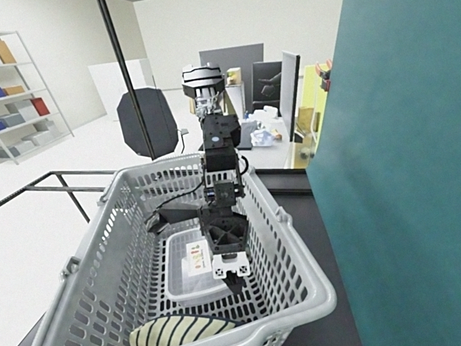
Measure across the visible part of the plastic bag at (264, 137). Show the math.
Actual size ≈ 14.0 cm
Edge pixels: (251, 137), (276, 137)
Apparent size = 276 − 251 = 25 px
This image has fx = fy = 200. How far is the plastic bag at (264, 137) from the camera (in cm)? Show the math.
Distance from the camera = focal length × actual size / apparent size = 200 × 14.0 / 25 = 112.0 cm
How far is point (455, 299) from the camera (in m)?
0.223
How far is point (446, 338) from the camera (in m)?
0.233
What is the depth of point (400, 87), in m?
0.313
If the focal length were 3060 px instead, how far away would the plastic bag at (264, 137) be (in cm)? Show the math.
Distance from the camera = focal length × actual size / apparent size = 3060 × 14.0 / 25 = 1713.6 cm
